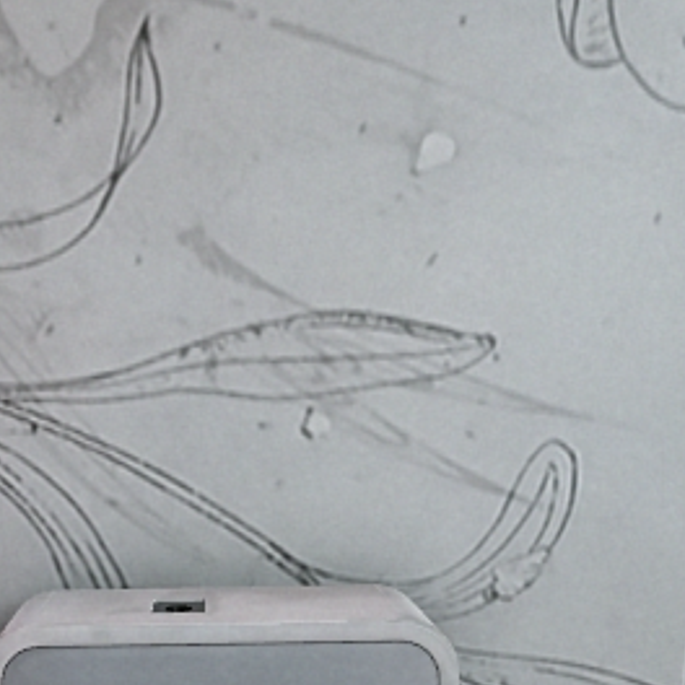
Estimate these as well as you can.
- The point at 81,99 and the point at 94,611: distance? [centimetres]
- 7.7 cm
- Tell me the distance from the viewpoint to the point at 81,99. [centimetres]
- 13.6 cm
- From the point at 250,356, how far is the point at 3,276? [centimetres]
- 4.1 cm
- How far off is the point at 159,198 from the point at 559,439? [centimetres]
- 7.3 cm
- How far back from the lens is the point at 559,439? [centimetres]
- 14.8 cm
